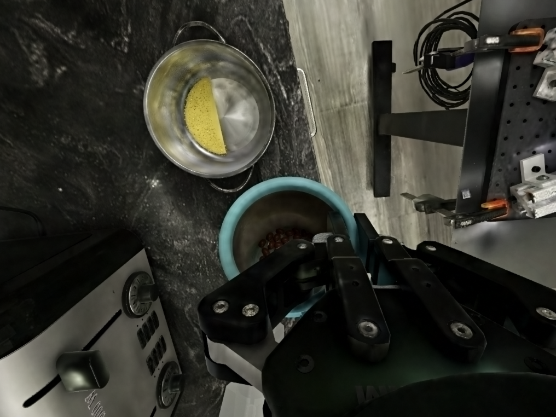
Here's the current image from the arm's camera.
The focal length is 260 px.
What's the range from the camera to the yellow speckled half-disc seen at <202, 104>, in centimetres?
28.8 centimetres
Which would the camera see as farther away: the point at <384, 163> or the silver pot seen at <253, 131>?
The point at <384, 163>
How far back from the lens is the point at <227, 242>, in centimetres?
15.5 centimetres
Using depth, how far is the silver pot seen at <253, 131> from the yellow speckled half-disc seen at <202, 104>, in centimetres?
6.1 centimetres
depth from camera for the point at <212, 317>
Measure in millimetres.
81 millimetres
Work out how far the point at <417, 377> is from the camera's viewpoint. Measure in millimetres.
63 millimetres
